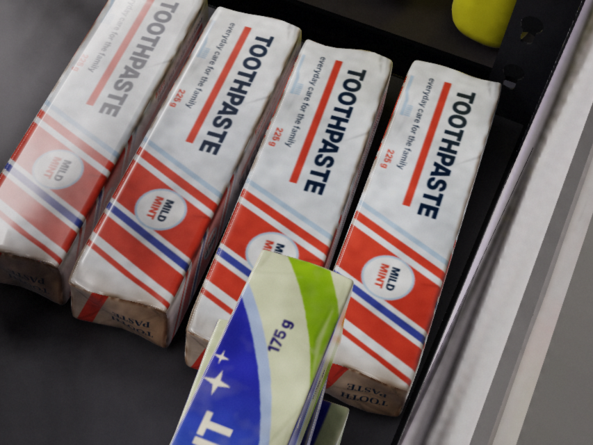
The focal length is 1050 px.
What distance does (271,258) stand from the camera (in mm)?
375

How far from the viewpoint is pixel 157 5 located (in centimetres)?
60.5

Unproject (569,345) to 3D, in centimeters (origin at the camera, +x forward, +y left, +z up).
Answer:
(21.6, -5.6, -2.5)

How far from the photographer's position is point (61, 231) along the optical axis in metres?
0.514

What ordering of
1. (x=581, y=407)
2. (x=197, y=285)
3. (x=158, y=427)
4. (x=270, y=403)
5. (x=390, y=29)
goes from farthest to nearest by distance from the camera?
(x=390, y=29) → (x=197, y=285) → (x=158, y=427) → (x=270, y=403) → (x=581, y=407)

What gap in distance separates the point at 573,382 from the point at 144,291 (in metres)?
0.315

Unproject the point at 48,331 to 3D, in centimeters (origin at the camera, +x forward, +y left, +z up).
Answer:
(52.3, 12.3, -5.4)

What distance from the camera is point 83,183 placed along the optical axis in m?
0.531

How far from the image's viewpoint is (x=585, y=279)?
22.6 cm

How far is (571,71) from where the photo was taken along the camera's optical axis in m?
0.637

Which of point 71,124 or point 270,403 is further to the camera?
point 71,124

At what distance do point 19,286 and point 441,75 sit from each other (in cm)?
25.7

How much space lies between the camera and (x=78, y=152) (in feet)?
1.779

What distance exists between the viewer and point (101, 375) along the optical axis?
0.511 m

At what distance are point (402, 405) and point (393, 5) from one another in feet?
0.953

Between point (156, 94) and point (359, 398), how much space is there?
0.652 feet

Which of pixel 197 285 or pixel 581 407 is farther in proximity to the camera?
pixel 197 285

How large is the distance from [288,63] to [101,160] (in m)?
0.123

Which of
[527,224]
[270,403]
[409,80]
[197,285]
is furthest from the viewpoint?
[409,80]

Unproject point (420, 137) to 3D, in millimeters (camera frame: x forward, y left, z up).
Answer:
(565, -67, 46)

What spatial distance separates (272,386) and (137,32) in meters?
0.305

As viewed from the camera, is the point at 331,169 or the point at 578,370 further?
the point at 331,169

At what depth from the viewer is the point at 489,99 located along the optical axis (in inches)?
22.92
